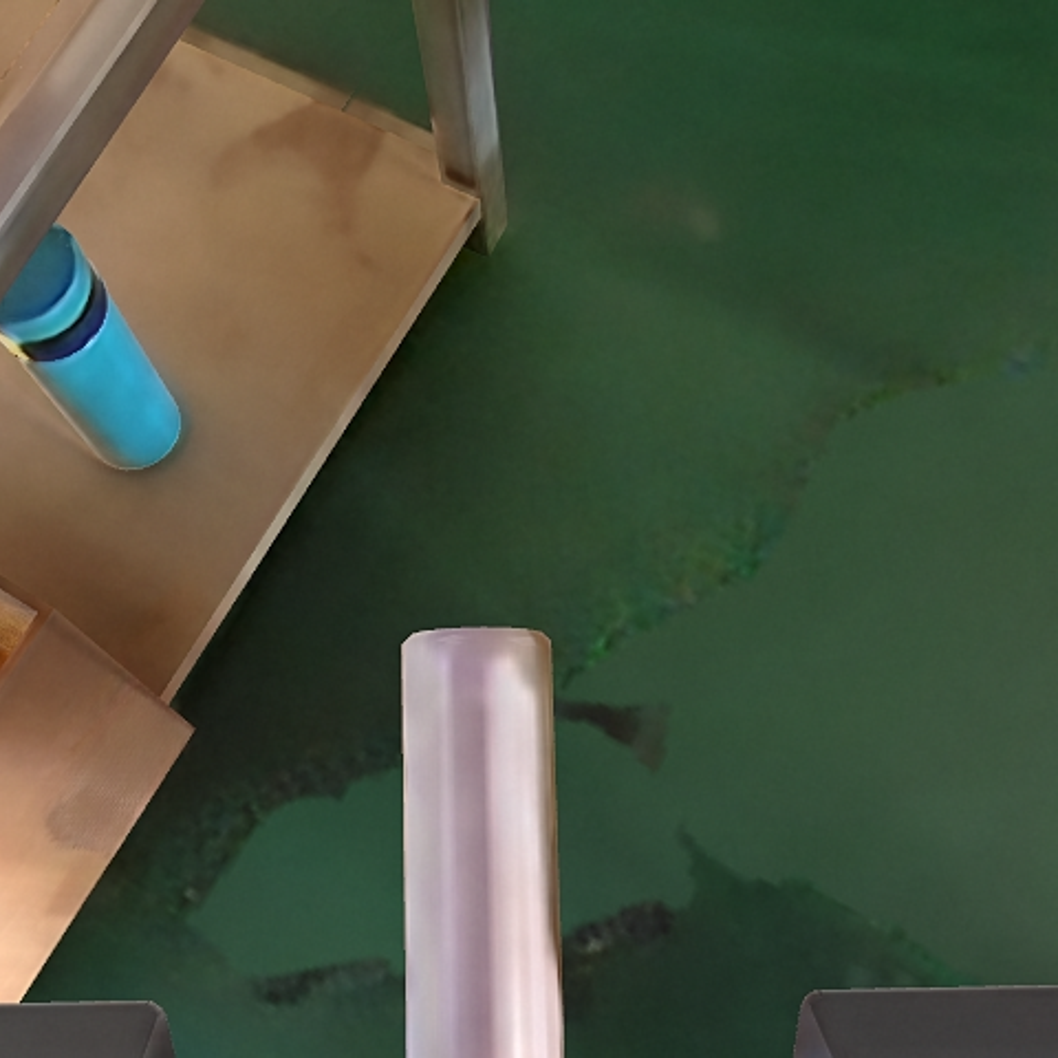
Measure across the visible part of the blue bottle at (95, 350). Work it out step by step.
True size: about 6.3 cm
Edges: (46, 393), (127, 323)
Size in the image = sqrt((127 - 46)^2 + (393 - 323)^2) = 107 px
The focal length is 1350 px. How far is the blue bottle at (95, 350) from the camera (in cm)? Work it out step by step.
Depth = focal length * true size / size in the image = 1350 * 6.3 / 107 = 79.5 cm
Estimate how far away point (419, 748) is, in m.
0.140
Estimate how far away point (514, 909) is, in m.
0.135
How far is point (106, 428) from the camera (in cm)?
84.2
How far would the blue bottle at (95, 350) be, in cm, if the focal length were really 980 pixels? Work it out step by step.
Depth = focal length * true size / size in the image = 980 * 6.3 / 107 = 57.7 cm
